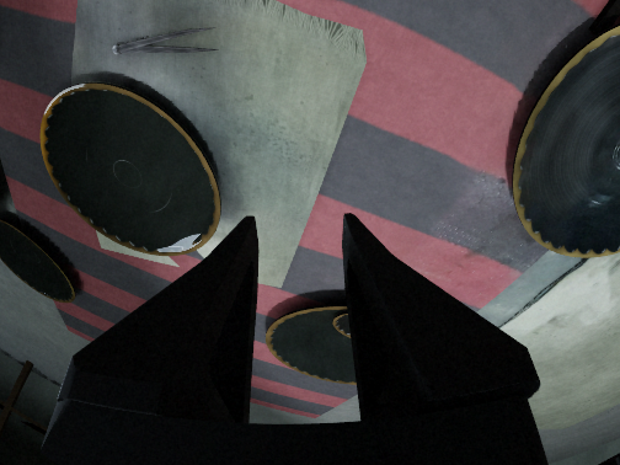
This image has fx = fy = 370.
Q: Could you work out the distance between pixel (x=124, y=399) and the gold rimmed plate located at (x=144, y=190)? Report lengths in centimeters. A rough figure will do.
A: 50 centimeters
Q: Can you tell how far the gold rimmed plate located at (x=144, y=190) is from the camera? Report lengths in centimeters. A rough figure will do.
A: 49 centimeters
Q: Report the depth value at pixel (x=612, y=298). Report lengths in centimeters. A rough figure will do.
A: 53 centimeters
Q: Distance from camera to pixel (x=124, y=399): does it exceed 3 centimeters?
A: yep
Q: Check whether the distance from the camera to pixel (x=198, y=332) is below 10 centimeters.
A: yep
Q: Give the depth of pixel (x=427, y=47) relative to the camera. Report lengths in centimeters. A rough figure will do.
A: 30 centimeters
